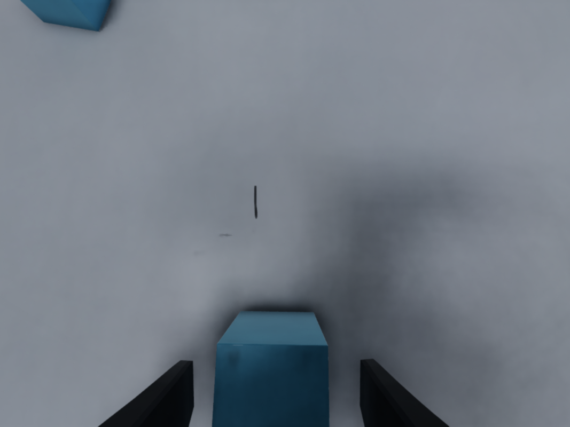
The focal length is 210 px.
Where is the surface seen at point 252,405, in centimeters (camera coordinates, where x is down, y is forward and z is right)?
(6.6, 7.2, -1.1)

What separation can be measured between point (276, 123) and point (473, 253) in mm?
138

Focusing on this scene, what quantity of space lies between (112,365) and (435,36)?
11.04 inches

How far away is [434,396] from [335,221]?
4.00 inches

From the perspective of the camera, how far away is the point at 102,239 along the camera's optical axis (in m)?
0.12

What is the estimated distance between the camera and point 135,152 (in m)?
0.13

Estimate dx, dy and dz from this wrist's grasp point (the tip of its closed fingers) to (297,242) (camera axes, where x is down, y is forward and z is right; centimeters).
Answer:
(-5.3, 3.2, 1.0)

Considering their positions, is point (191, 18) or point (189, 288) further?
point (191, 18)

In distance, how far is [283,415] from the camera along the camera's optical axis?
72mm

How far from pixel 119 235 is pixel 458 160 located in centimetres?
20.7

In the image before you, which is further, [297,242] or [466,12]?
[466,12]

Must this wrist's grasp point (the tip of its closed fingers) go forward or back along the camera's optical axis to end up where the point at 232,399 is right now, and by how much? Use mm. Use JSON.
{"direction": "back", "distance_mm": 17}

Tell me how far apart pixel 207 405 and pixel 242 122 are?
0.16 metres

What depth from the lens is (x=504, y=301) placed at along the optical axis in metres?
0.12

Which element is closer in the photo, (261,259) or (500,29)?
(261,259)

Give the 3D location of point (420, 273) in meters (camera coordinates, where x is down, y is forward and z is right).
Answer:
(0.033, 0.118, 0.076)

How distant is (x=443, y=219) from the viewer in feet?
0.40

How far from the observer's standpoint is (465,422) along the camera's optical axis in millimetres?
107

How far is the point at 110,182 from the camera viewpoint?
0.13 metres

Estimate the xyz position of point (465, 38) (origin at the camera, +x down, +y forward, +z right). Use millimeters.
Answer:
(-119, 143, 122)

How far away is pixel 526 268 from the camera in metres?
0.12

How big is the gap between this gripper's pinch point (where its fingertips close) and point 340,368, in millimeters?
40

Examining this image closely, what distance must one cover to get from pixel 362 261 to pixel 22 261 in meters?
0.19

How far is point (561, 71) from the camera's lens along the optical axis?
139mm

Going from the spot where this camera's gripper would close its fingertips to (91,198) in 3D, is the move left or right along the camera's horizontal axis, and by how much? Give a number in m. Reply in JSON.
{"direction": "left", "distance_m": 0.112}
